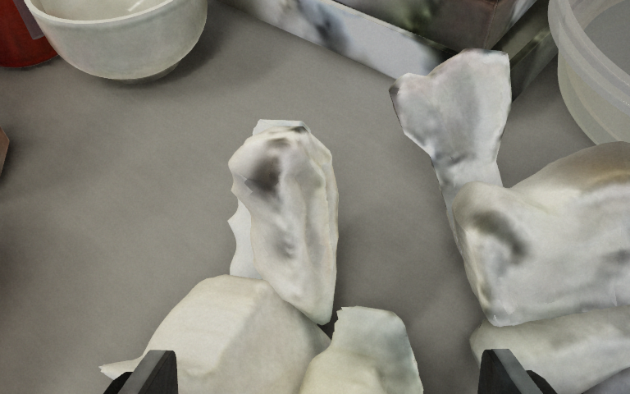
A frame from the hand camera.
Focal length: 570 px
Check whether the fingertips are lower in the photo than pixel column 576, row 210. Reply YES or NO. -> YES.
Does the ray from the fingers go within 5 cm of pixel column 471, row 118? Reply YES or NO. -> NO.
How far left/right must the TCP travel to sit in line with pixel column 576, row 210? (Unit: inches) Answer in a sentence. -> With respect to the gripper tips, the lateral displacement of pixel column 576, row 210 is 4.5 in to the right.
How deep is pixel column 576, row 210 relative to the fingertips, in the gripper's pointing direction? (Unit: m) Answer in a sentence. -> In the gripper's forward direction, the gap from the tips to pixel column 576, row 210 measures 0.087 m.
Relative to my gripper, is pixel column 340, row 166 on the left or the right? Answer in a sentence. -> For alignment with pixel column 340, row 166, the direction of travel is right.
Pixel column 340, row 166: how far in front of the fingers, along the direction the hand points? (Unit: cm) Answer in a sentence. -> The fingertips would draw even with pixel column 340, row 166 after a forward move of 20.9 cm.
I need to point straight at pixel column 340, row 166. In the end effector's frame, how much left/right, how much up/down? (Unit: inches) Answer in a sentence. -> To line the gripper up with pixel column 340, row 166 in its own frame, it should move 0.5 in to the right and 1.5 in up.
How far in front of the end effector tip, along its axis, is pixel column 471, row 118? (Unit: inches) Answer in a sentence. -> The axial distance from the jaws to pixel column 471, row 118 is 5.3 in.
